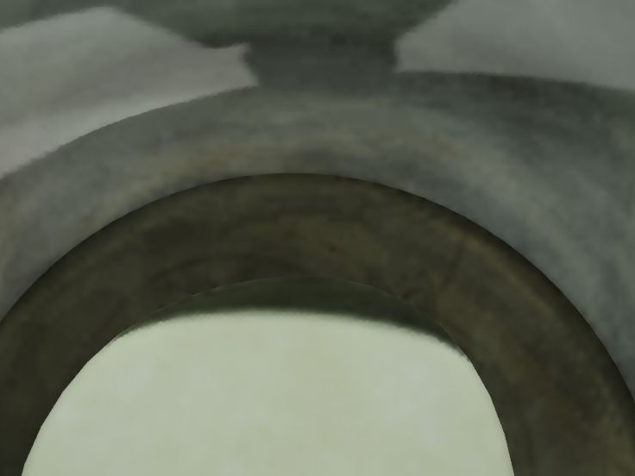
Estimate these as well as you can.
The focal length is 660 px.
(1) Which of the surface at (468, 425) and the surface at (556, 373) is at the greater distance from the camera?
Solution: the surface at (556, 373)
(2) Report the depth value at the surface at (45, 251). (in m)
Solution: around 0.151 metres
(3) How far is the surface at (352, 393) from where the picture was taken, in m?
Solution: around 0.095 metres
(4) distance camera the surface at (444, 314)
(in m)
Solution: around 0.171 metres
